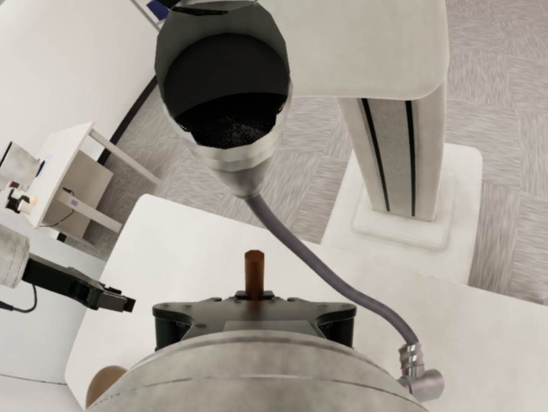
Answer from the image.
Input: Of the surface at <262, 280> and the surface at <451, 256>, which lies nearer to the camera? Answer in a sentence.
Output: The nearer one is the surface at <262, 280>.
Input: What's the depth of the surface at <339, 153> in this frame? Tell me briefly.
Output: 56.2 inches or so.
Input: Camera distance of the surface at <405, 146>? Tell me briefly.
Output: Around 20.3 inches.
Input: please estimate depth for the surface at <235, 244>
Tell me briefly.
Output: Roughly 20.6 inches from the viewpoint.
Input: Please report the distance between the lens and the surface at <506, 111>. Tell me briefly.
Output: Depth: 43.4 inches.
